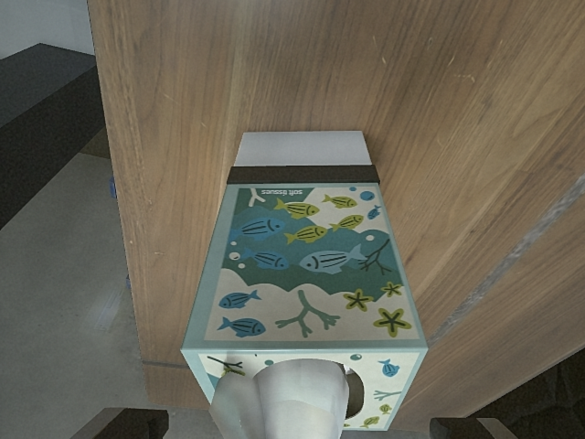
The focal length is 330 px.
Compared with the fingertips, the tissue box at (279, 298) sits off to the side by 11 mm to the left.
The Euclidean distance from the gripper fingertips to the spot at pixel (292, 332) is 73 mm.
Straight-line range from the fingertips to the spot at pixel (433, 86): 278 mm.
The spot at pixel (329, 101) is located 257 mm from the end effector's fingertips.
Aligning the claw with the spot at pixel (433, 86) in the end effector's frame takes 111 mm to the right and 174 mm up.
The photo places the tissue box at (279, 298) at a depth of 173 mm.
